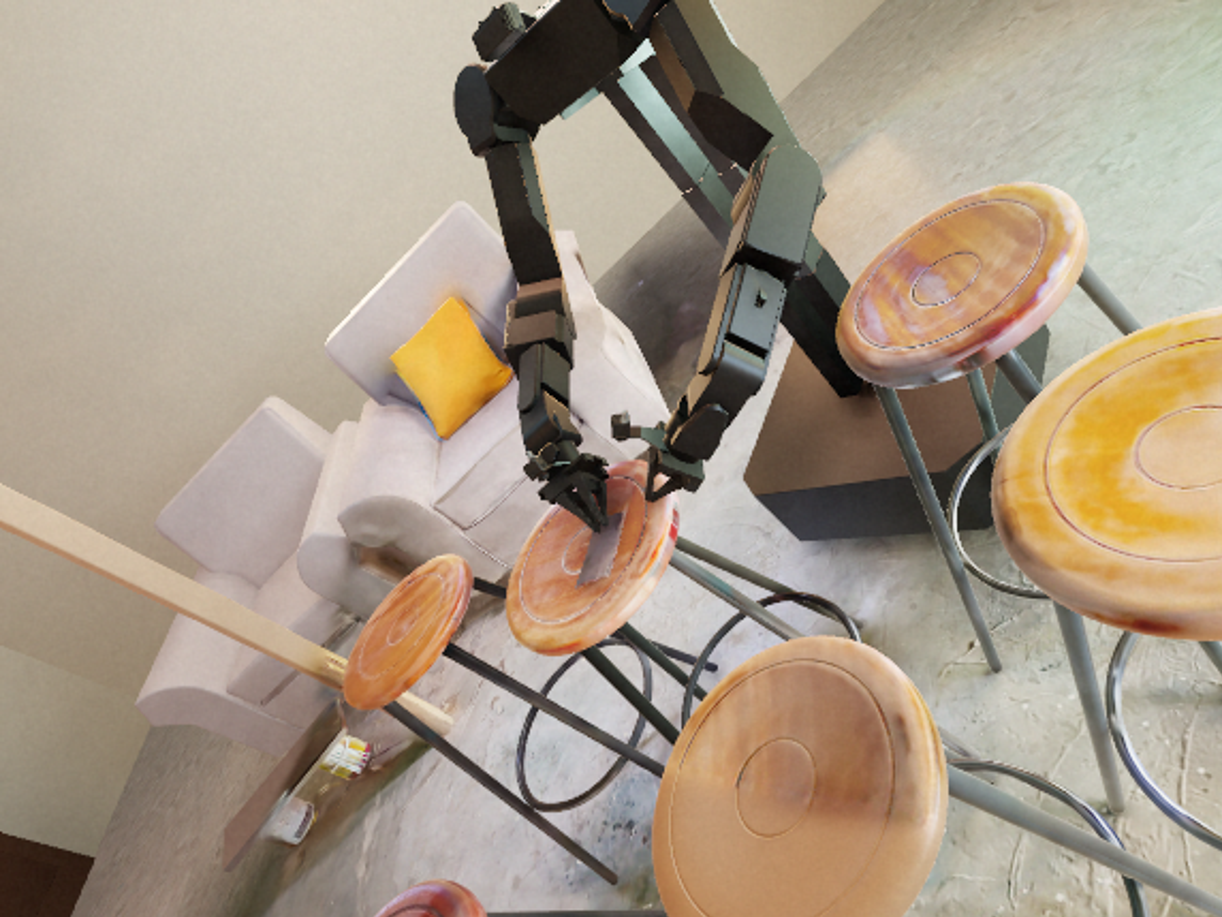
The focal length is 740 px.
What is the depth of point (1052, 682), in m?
1.336
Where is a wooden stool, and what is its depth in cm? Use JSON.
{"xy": [795, 873], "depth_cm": 60.2}
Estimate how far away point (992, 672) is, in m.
1.419
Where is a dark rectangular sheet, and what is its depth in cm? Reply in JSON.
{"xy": [601, 558], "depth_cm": 106.5}
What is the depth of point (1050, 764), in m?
1.262
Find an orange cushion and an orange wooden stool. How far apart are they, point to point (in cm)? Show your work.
Orange cushion: at (445, 355), depth: about 265.5 cm
Orange wooden stool: at (530, 595), depth: about 113.3 cm
Offset in the image plane: about 92.6 cm
Depth offset = 265.5 - 113.3 = 152.2 cm
Straight-line distance = sqrt(offset in the image plane^2 + depth offset^2) = sqrt(92.6^2 + 152.2^2) = 178.2 cm
